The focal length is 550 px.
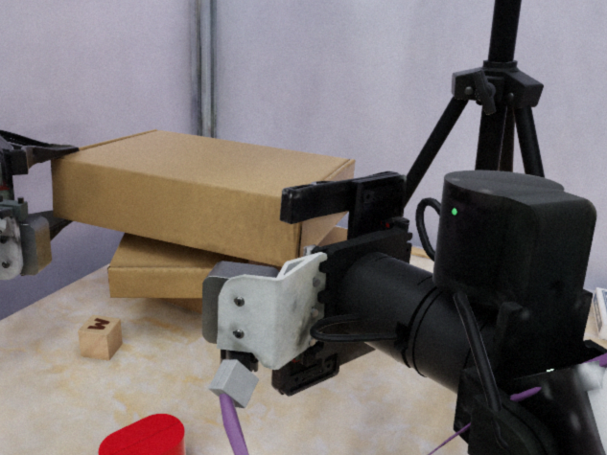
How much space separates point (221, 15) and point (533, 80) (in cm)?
56.3

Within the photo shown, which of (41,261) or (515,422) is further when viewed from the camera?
(41,261)

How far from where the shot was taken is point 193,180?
19.36 inches

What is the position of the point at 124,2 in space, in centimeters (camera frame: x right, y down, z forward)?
(-23.4, -29.4, 71.4)

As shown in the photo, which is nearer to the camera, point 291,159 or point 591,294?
point 591,294

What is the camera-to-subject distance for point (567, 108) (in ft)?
2.207

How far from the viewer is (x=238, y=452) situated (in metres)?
0.274

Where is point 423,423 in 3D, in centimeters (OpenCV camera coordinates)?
(10.4, 17.1, 48.0)

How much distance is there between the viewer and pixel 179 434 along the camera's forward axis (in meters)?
0.403

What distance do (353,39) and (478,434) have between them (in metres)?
0.626

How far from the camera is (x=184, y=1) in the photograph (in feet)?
2.684

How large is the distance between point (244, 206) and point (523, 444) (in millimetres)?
313

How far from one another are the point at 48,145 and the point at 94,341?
7.91 inches

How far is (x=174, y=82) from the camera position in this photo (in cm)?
83.9

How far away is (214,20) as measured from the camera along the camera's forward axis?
0.839m

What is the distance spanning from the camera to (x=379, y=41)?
74.5 centimetres

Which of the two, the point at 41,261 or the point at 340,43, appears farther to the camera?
the point at 340,43

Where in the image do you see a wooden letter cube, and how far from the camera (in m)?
(102, 333), 0.513 m
